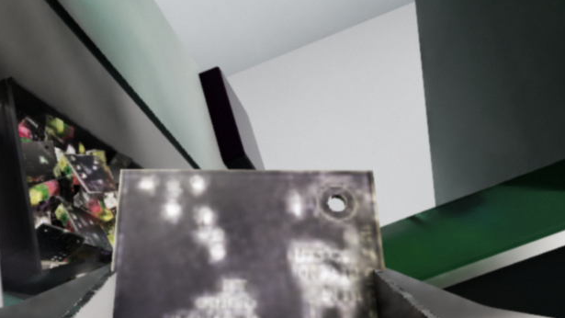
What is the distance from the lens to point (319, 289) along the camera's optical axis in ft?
0.299

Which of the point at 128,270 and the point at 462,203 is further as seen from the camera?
the point at 462,203

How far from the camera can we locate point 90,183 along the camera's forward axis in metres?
0.470

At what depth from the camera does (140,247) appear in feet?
0.300

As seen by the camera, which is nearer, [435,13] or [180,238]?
[180,238]

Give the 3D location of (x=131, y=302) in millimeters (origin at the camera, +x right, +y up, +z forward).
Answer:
(-21, -20, 88)

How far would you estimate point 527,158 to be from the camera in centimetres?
66.4

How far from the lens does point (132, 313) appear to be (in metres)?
0.087

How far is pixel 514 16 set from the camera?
1.758ft

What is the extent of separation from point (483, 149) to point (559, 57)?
37.0cm

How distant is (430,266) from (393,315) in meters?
0.358

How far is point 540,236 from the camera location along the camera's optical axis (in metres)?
0.420

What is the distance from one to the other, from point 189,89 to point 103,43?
0.460 meters

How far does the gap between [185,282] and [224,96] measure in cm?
129.1

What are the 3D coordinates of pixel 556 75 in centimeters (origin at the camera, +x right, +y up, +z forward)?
(20.8, 6.4, 50.1)

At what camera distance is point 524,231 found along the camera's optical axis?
1.385 feet

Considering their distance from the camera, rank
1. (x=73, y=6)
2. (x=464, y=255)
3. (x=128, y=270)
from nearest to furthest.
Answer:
1. (x=128, y=270)
2. (x=464, y=255)
3. (x=73, y=6)
